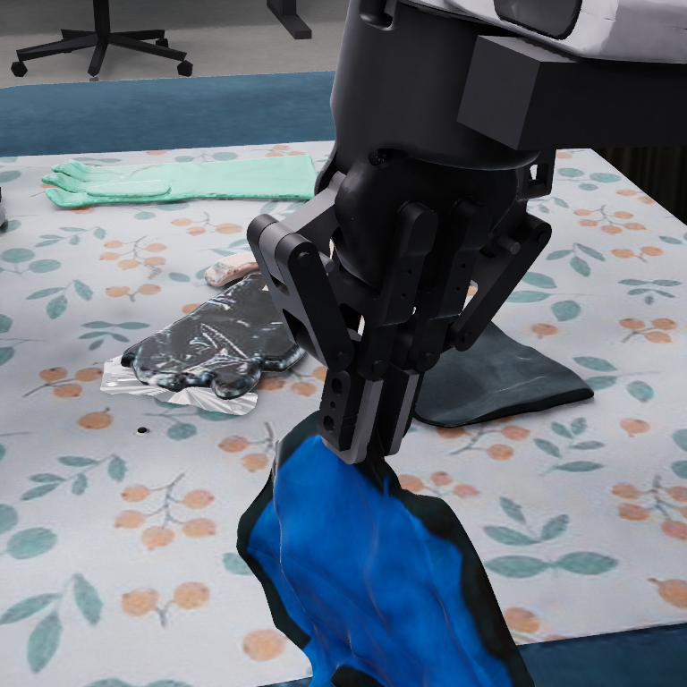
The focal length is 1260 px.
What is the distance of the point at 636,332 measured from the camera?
3.388 ft

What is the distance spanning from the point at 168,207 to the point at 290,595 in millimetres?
766

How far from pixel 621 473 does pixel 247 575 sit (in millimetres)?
268

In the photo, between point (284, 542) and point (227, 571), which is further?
point (227, 571)

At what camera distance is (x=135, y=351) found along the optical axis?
3.155ft

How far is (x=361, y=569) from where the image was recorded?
19.78 inches

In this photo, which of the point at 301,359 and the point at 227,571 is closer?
the point at 227,571

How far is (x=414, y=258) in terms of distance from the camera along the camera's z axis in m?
0.433

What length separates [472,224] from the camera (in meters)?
0.440

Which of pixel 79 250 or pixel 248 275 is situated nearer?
pixel 248 275

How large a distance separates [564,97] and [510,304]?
735 millimetres

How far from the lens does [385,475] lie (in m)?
0.473

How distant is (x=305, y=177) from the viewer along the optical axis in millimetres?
1341

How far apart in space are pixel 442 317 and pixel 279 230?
0.261ft

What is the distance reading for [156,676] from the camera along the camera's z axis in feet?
2.168

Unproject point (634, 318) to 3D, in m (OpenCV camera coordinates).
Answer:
(0.244, -0.021, 1.056)

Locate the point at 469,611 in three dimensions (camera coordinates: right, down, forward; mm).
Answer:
(46, 98, 462)
